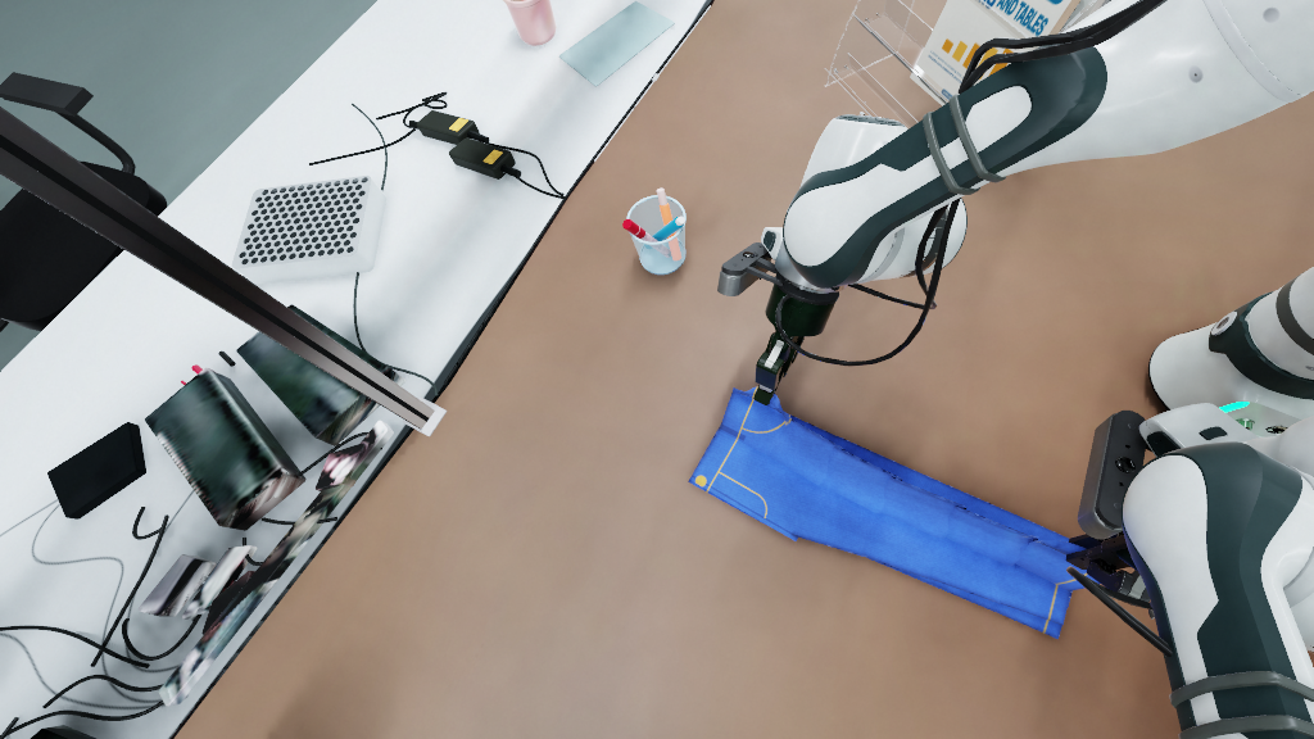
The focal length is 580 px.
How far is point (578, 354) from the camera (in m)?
0.926
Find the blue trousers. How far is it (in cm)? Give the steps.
Position in the image: (952, 553)
Edge pixels: (878, 563), (922, 473)
Apparent span = √((922 - 878)² + (563 - 473)²) = 100 px
Actual span ≈ 13.8 cm
Depth = focal length · actual span / apparent span = 580 · 13.8 / 100 = 80.0 cm
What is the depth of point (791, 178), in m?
1.013
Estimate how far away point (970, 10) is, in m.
0.834
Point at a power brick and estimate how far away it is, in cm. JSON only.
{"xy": [475, 154], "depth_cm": 108.8}
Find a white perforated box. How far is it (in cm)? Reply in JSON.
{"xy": [326, 212], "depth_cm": 104.6}
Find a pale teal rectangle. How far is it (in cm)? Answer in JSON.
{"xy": [581, 55], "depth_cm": 120.3}
